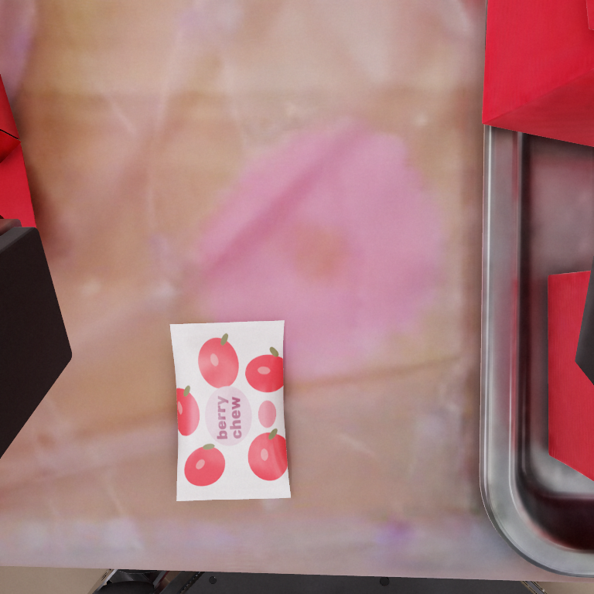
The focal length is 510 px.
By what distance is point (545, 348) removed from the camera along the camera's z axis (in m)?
0.19

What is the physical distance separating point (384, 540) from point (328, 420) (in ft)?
0.17

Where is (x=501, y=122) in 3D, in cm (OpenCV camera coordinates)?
(6.7, -5.7, 16.6)

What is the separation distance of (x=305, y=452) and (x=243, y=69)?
14.8 centimetres

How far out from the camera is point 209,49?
0.634ft

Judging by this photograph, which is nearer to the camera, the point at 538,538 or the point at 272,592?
the point at 538,538

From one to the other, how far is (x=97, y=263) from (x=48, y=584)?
3.361ft

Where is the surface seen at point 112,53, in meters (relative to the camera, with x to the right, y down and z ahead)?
(-0.071, -0.093, 0.194)

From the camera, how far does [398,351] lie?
7.56 inches

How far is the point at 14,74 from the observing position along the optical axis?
196 mm

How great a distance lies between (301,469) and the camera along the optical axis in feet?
0.64

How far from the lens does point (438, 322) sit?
19.2cm

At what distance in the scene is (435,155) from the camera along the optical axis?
192mm

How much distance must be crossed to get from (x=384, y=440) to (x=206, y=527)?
0.08 metres

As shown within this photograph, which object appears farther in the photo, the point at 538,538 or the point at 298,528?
the point at 298,528

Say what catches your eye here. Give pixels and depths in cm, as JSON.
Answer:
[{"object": "white packet", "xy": [237, 465], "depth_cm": 18.8}]

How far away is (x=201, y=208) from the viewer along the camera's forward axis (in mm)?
194

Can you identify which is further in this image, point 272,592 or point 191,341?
point 272,592
